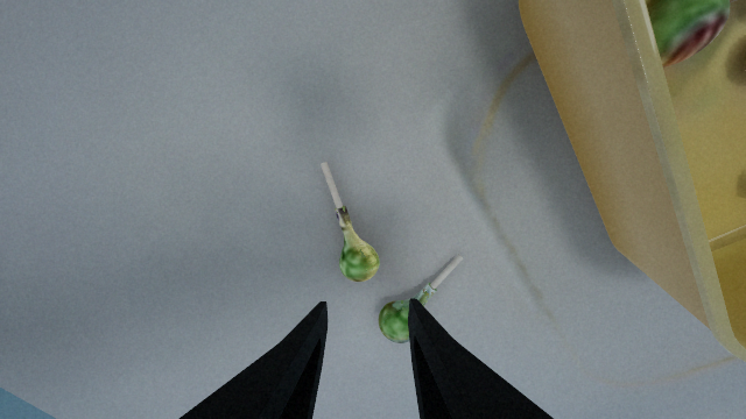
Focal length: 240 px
<question>How far should the end effector advance along its axis to be level with the lollipop at (354, 263)?</question>
<answer>0.042 m more.</answer>
<question>fingertips to the surface at (399, 317), full move in tool frame pls</question>
<answer>That's 0.021 m right, 0.048 m down and 0.042 m forward.</answer>
<question>How big is the sideways gap from the hand to the lollipop at (354, 263), and which way?</question>
<answer>Approximately 0.009 m left.</answer>
<question>how should u move the fingers to reach the surface at (720, 137) (side, height, depth)</question>
<answer>0.192 m right, 0.072 m up and 0.051 m forward in the hand's frame.</answer>
<question>Work out how much the end effector should move sideways and vertically to point at the surface at (611, 108).</question>
<answer>0.091 m right and 0.085 m up, then it's aligned.</answer>
<question>After a 0.03 m push forward along its pointing axis, is the end effector still shy of the surface at (611, 108)? True or false?</question>
<answer>false</answer>
